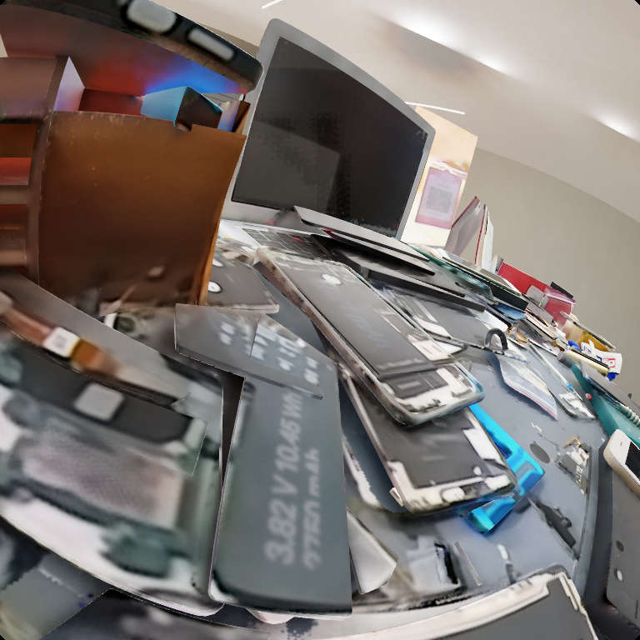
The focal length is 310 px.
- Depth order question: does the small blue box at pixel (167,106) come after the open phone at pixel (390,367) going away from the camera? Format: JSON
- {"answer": false}
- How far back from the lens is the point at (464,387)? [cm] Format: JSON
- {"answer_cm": 14.8}
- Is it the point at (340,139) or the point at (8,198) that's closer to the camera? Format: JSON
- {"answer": "point at (8,198)"}
